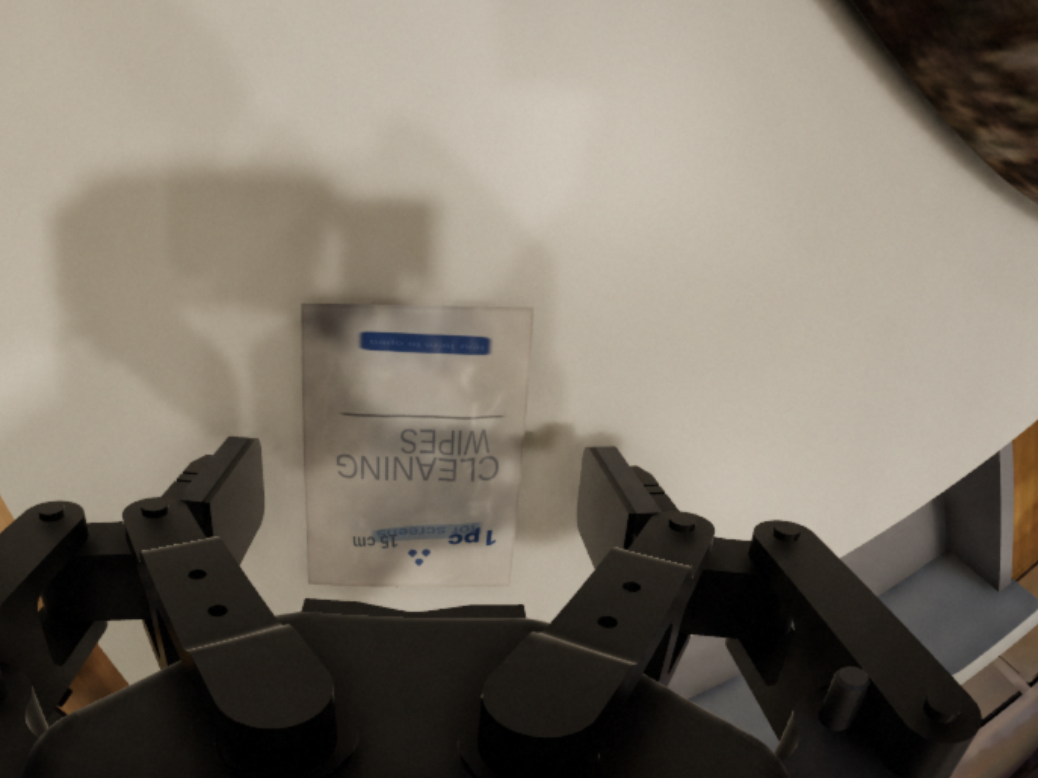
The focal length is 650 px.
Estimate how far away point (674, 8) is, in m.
0.146
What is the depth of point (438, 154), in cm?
15.4
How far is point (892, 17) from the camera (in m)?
0.128
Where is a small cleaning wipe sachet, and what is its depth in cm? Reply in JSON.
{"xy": [407, 413], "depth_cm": 16.3}
